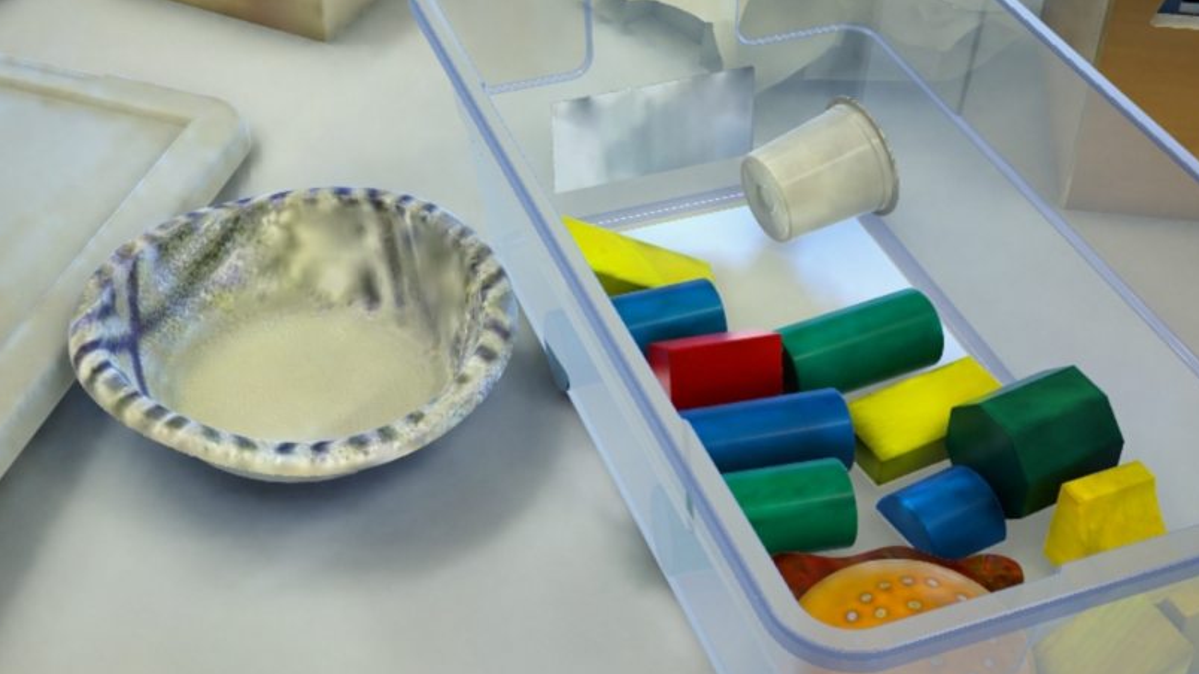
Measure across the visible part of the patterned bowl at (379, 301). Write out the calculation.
Actual size: about 14.7 cm
Edge pixels: (74, 373), (515, 300)
Size in pixels = sqrt((515 - 74)^2 + (373 - 300)^2) = 447 px
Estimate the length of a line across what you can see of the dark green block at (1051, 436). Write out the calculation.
Actual size: about 4.8 cm
Edge pixels: (971, 469), (1113, 412)
Size in pixels = sqrt((1113 - 971)^2 + (469 - 412)^2) = 153 px
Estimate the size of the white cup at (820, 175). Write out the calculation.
Actual size: about 6.0 cm
Edge pixels: (751, 210), (886, 143)
Size in pixels = sqrt((886 - 751)^2 + (210 - 143)^2) = 151 px
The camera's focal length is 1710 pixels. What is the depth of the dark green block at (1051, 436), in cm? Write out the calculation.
Depth = focal length * actual size / size in pixels = 1710 * 4.8 / 153 = 53.6 cm
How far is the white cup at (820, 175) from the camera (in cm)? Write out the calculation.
Depth = focal length * actual size / size in pixels = 1710 * 6.0 / 151 = 67.9 cm
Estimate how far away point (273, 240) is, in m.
0.634
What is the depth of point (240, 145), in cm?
71.0
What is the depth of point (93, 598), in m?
0.532
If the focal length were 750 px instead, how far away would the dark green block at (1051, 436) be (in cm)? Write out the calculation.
Depth = focal length * actual size / size in pixels = 750 * 4.8 / 153 = 23.5 cm
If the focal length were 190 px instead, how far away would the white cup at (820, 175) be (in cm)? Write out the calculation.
Depth = focal length * actual size / size in pixels = 190 * 6.0 / 151 = 7.5 cm
